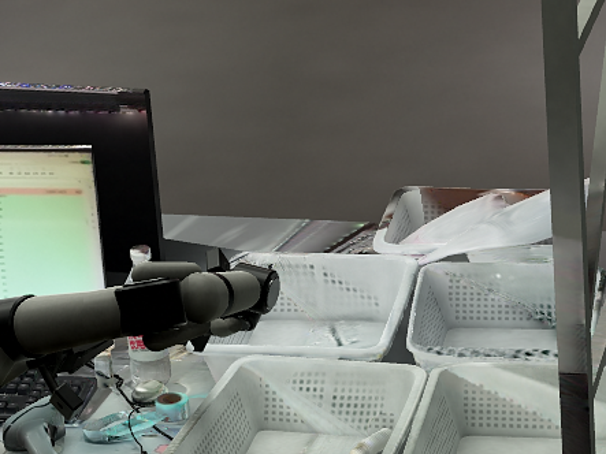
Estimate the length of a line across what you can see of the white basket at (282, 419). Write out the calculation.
True size ~ 32.9 cm
Opposite edges: (179, 431), (398, 451)
Size in the image = sqrt((398 - 179)**2 + (451 - 431)**2) = 220 px
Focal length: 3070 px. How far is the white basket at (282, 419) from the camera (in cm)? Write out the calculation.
Distance = focal length * true size / size in the image = 3070 * 32.9 / 220 = 459.1 cm
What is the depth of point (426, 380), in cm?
456.4
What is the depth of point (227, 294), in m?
4.132
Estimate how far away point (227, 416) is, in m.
4.561
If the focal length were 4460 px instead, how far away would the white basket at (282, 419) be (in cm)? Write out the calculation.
Distance = focal length * true size / size in the image = 4460 * 32.9 / 220 = 667.0 cm
